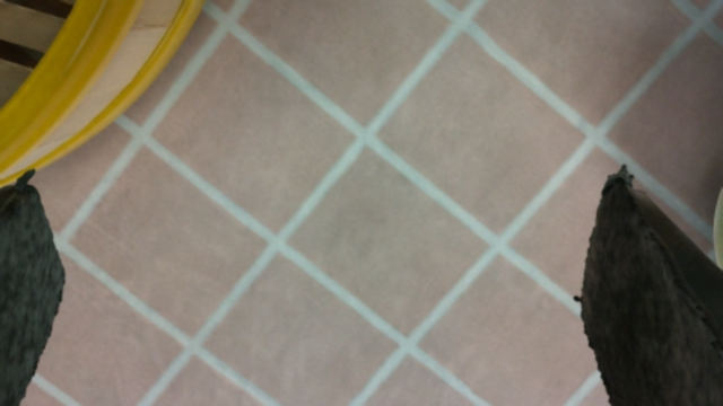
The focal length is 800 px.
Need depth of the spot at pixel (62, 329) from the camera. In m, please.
Depth: 0.229m.
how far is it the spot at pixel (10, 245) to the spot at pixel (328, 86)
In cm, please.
Around 11.5cm, point to point.
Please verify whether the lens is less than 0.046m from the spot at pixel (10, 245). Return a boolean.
false
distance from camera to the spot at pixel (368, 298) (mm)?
About 226mm from the camera.
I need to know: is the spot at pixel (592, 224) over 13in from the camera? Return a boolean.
false
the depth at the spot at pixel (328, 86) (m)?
Its depth is about 0.213m.
